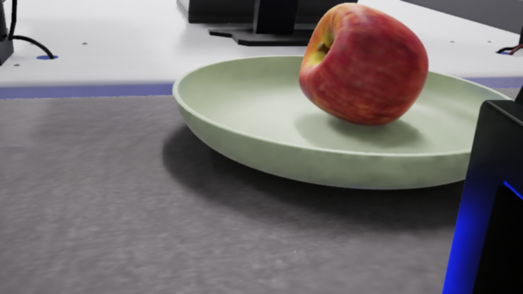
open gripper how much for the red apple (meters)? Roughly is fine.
0.07 m
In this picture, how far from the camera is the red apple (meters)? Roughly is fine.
0.30 m
